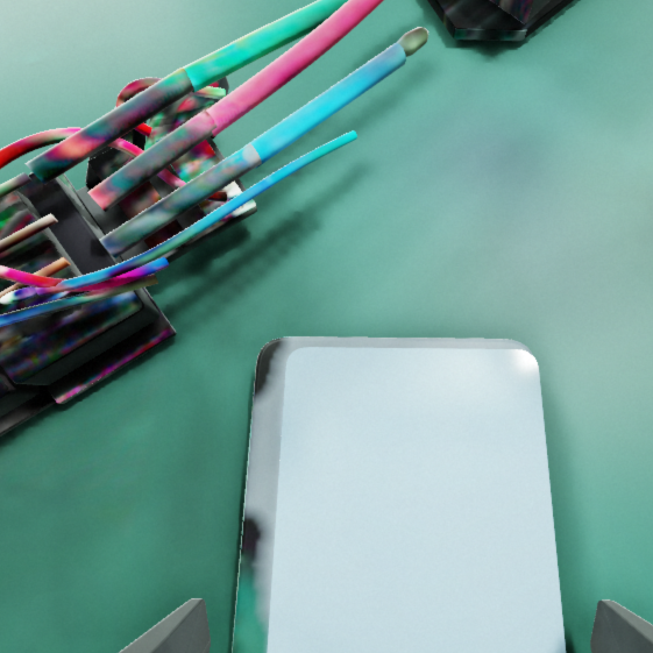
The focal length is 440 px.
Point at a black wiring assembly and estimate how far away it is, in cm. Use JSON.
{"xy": [27, 242], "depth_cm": 10.1}
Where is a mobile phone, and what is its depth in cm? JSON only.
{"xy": [389, 645], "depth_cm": 9.9}
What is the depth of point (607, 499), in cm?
11.7
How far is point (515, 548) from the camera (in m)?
0.10
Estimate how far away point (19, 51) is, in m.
0.16
